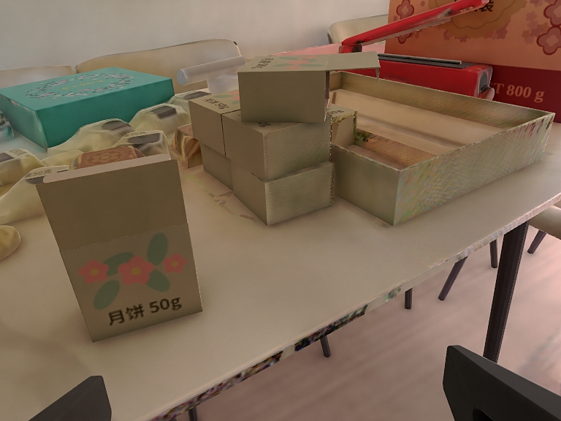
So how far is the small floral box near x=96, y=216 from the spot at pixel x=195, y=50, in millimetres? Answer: 1006
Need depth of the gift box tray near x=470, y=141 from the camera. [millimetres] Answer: 594
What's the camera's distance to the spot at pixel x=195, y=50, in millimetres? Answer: 1149
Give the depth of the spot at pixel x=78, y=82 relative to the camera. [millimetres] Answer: 806
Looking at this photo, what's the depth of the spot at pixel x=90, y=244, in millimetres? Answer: 269
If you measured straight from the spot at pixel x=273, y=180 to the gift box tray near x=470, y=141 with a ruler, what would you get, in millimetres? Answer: 327
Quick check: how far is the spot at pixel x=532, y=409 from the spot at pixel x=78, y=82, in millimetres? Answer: 908
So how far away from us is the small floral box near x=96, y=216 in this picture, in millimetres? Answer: 261
